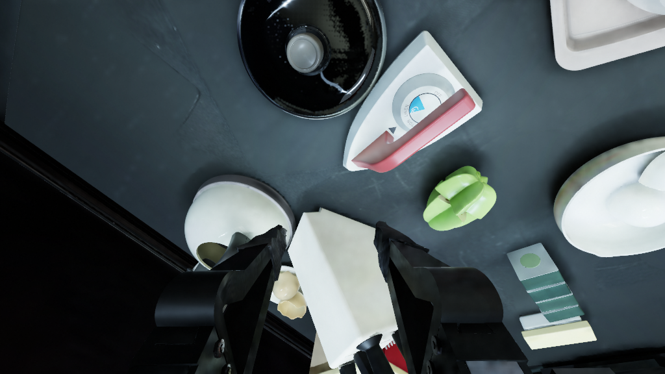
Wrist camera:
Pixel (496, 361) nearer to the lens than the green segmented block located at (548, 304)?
yes
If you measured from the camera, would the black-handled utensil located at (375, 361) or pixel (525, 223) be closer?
The black-handled utensil located at (375, 361) is closer.
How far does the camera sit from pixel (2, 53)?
Somewhere near 26.5cm.
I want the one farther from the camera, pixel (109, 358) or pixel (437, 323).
I'd go with pixel (109, 358).
